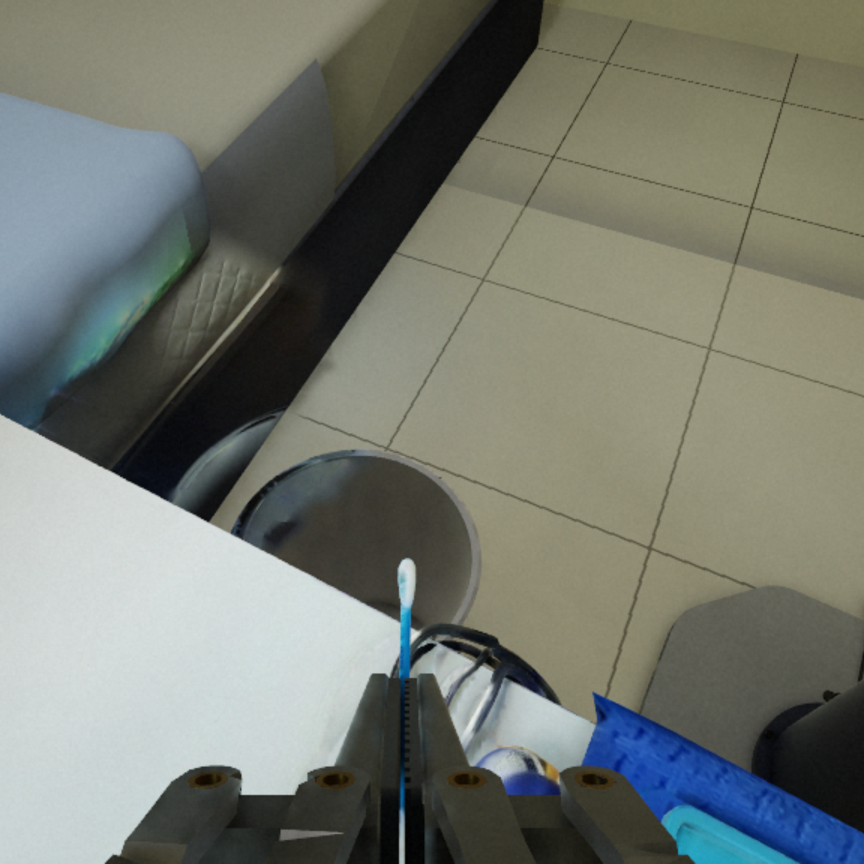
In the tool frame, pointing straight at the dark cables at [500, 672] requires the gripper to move down.
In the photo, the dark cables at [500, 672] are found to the right of the gripper.
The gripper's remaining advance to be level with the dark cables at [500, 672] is 8.2 cm.
